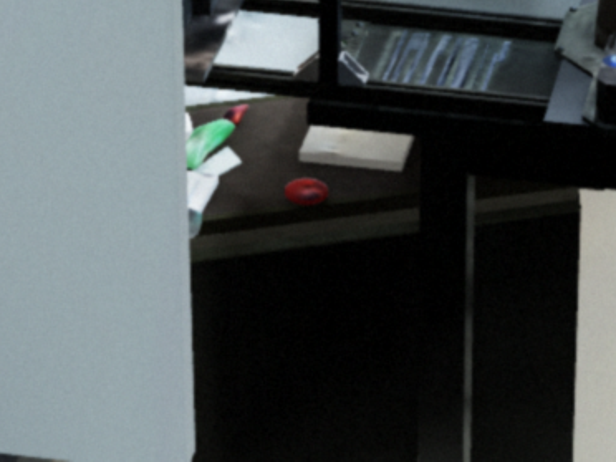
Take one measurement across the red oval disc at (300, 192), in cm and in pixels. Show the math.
Actual span ≈ 4.5 cm
Edge pixels: (285, 192), (327, 192)
Apparent span = 327 - 285 = 42 px
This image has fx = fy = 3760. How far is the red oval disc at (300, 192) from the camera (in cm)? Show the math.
Distance = focal length * actual span / apparent span = 3760 * 4.5 / 42 = 402.9 cm
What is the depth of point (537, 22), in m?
3.929
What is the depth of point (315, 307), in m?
3.993
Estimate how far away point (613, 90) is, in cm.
369.3
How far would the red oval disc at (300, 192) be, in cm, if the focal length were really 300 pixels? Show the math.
Distance = focal length * actual span / apparent span = 300 * 4.5 / 42 = 32.1 cm
